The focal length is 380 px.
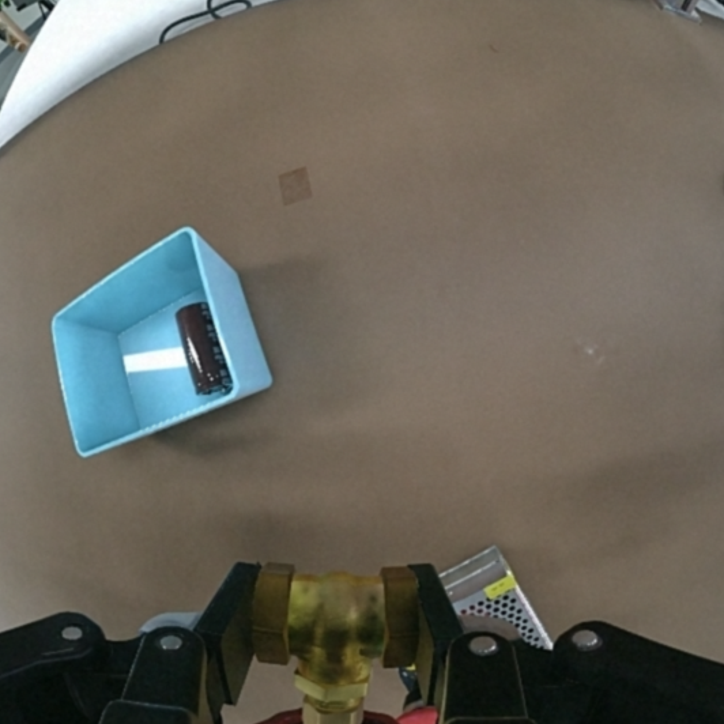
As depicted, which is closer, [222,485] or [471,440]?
[471,440]

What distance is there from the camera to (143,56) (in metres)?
0.301

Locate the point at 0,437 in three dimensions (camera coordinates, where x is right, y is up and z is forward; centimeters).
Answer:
(-44.5, -10.6, 30.8)

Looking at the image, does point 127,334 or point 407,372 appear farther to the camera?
point 127,334

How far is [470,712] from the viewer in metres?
0.035

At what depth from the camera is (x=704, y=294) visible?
0.700ft

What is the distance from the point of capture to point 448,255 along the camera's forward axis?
245 mm

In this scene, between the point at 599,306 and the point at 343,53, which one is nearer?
the point at 599,306

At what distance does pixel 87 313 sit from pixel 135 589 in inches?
10.28

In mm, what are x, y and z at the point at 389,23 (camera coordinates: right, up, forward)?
(32, 325, 260)

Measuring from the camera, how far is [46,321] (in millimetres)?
299

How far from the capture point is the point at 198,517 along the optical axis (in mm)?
263

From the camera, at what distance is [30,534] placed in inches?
11.67

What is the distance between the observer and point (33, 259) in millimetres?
309

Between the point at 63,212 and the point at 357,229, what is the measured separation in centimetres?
34.2

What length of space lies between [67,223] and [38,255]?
5.9 centimetres

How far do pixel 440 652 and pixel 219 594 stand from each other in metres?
0.049
